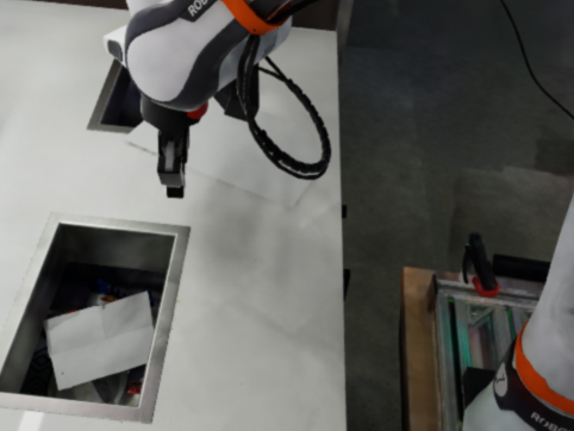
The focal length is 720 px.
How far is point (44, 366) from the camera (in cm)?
105.4
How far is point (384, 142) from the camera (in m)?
2.52
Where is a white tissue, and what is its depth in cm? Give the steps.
Position in the image: (74, 361)
Edge pixels: (93, 306), (111, 373)
Apparent span = √((111 − 93)² + (373 − 306)²) = 69 px
Actual span ≈ 9.0 cm
Depth = focal length × actual span ÷ apparent span = 720 × 9.0 ÷ 69 = 93.9 cm
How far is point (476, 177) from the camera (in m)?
2.41
